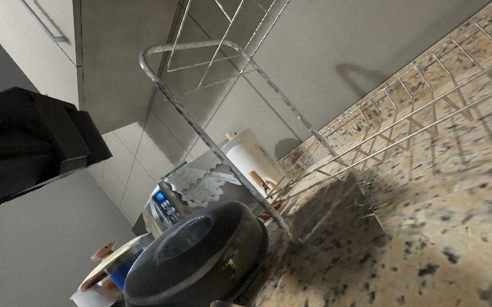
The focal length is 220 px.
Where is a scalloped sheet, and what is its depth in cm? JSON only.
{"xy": [194, 170], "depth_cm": 68.5}
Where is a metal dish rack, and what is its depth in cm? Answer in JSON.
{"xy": [191, 44], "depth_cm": 43.2}
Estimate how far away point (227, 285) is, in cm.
30.3
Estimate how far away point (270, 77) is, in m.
0.702
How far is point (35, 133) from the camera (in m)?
0.241
